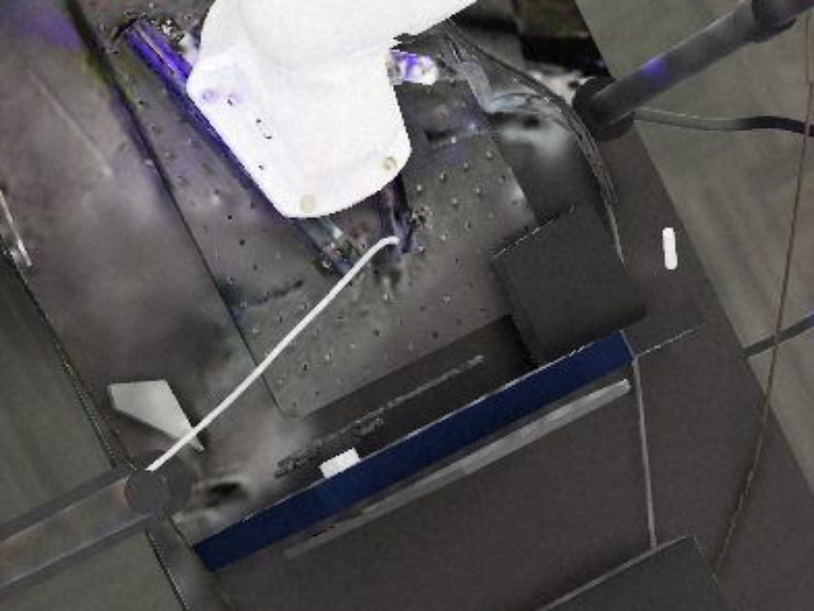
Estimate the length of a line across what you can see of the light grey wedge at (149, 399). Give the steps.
True span ≈ 7.0 cm
Edges: (116, 383), (186, 417)
Apparent span = √((186 − 116)² + (417 − 383)²) = 78 px
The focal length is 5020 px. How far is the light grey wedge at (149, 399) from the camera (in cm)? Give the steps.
Distance = focal length × true span / apparent span = 5020 × 7.0 / 78 = 450.5 cm
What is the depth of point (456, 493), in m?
4.615
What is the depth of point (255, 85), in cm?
445.0
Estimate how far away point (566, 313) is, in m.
4.620
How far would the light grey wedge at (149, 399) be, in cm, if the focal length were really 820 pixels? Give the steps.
Distance = focal length × true span / apparent span = 820 × 7.0 / 78 = 73.6 cm
